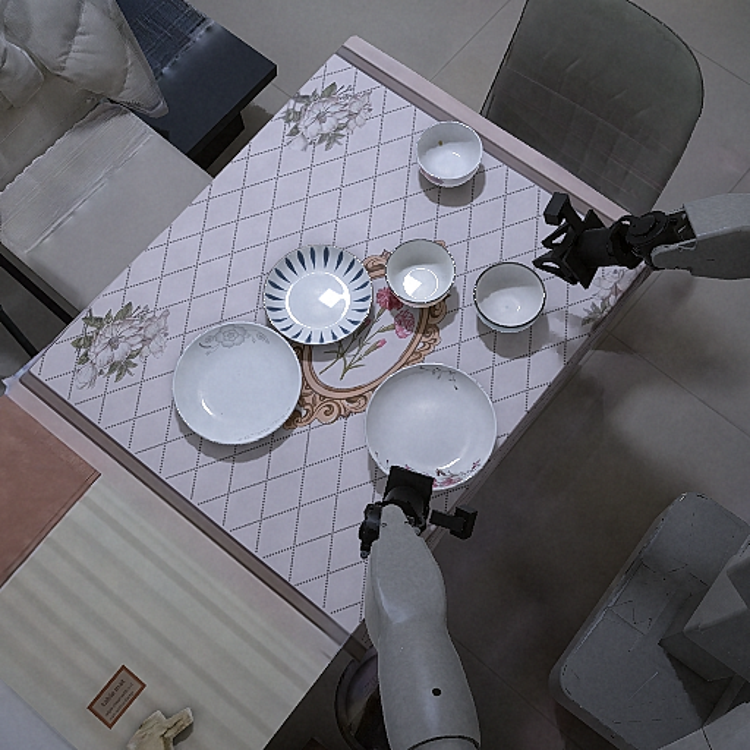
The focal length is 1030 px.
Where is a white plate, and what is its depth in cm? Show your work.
Pixel: (412, 412)
Edge pixels: (367, 404), (494, 445)
Span in the image = √((494 - 367)² + (445 - 404)²) = 133 px
Physical span ≈ 20.8 cm
Depth = focal length × physical span / span in the image = 1030 × 20.8 / 133 = 161.1 cm
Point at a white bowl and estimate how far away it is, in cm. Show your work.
Pixel: (454, 141)
Edge pixels: (416, 153), (481, 153)
Span in the image = 481 - 416 = 65 px
Physical span ≈ 11.4 cm
Depth = focal length × physical span / span in the image = 1030 × 11.4 / 65 = 180.6 cm
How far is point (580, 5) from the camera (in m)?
1.832
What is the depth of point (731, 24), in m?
2.780
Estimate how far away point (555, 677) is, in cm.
206.0
